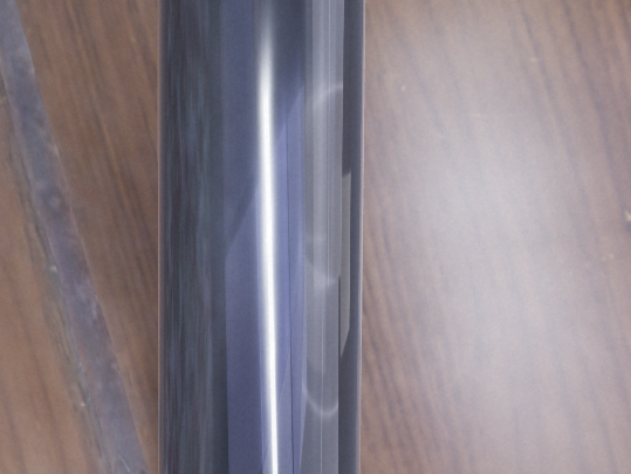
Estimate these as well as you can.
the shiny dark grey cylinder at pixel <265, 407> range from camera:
4 in
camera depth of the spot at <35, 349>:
9 in
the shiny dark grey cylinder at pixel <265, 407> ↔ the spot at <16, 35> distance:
8 in
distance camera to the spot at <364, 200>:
8 in
